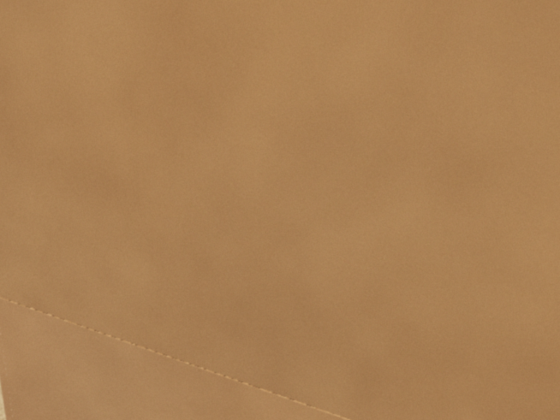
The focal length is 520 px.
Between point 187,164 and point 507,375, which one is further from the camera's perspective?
point 187,164

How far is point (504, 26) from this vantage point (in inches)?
5.90

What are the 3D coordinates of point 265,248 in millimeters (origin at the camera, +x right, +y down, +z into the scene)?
(-6, 15, 203)

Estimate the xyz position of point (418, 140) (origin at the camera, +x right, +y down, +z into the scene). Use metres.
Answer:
(0.044, -0.022, 0.169)

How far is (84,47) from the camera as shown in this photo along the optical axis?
0.20 m

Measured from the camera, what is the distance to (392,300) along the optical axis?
0.19 meters

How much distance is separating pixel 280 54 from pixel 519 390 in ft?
0.46

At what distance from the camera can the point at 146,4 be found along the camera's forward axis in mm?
189

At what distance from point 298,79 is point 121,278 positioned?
125 millimetres

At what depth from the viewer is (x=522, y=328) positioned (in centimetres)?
17.6

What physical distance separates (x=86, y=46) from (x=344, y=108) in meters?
0.11

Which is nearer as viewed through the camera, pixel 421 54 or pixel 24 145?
pixel 421 54

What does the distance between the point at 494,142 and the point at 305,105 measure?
0.200 ft

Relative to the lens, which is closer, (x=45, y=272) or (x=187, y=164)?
(x=187, y=164)

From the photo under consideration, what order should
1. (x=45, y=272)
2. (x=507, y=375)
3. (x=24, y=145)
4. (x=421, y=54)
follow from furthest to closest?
(x=45, y=272)
(x=24, y=145)
(x=507, y=375)
(x=421, y=54)

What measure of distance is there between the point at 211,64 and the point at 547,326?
144 millimetres

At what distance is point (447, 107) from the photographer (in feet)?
0.53

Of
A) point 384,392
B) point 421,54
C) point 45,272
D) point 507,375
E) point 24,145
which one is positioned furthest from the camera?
point 45,272

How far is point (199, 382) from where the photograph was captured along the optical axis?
240 millimetres

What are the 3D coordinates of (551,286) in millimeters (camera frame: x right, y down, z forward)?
(85, 24, 168)

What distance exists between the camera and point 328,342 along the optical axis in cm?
20.6

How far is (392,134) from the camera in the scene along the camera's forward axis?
0.561 feet

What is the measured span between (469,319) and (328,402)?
0.07 meters
